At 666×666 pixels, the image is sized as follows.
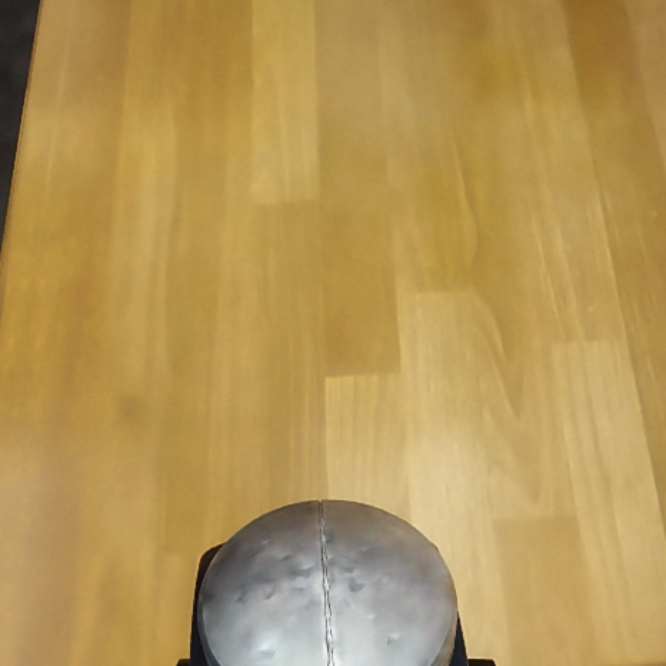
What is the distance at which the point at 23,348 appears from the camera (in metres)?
0.314

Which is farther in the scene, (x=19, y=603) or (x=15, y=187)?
(x=15, y=187)

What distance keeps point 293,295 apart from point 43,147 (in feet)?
0.413

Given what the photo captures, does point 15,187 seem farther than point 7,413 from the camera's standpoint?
Yes

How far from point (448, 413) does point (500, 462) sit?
24 mm

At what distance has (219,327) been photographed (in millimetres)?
313

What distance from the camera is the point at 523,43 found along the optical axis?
36.0 cm

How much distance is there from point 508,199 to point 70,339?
0.173m

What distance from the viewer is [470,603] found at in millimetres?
269

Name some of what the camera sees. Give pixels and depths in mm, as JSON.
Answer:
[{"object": "silver-topped black container", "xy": [320, 620], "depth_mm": 99}]

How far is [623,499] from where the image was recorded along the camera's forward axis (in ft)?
0.918

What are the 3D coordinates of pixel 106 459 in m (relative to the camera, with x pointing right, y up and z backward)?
(-0.078, -0.043, -0.295)

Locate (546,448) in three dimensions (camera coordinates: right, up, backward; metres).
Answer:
(0.072, -0.039, -0.288)

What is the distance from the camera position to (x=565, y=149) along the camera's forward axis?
337 mm

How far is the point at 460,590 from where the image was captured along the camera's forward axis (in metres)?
0.271

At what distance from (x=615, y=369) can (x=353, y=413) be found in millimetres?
93

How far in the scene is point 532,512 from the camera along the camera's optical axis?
28.0 cm

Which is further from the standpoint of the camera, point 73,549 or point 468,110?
point 468,110
